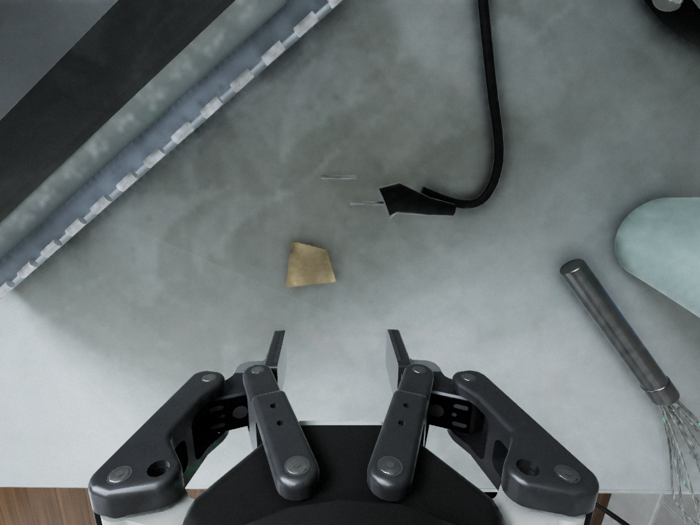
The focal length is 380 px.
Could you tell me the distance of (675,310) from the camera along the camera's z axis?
11.65 inches

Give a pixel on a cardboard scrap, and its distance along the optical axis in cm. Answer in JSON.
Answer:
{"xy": [305, 259], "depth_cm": 26.2}

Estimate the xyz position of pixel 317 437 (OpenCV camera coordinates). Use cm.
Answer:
(-1.1, 5.6, 12.1)

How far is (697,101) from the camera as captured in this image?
0.25 m

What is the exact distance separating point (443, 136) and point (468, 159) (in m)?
0.02

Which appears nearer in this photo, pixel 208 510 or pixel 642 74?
pixel 208 510

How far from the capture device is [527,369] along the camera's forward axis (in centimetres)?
30.3

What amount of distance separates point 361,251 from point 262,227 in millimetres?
70

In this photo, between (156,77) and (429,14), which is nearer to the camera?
(156,77)

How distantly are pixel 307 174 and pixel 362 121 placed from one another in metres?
0.05

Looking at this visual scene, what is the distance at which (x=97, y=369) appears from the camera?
27.8 cm

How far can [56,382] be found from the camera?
0.28 metres

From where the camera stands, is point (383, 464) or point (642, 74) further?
point (642, 74)

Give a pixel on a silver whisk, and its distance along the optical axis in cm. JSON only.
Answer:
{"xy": [623, 342], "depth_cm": 27.5}

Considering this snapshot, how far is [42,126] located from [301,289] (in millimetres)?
179

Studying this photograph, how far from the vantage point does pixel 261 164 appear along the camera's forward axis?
244 millimetres

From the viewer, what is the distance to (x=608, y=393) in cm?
31.4

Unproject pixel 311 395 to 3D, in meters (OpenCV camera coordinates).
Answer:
(-0.031, 0.105, 0.297)

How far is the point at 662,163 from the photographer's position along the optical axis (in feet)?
0.86
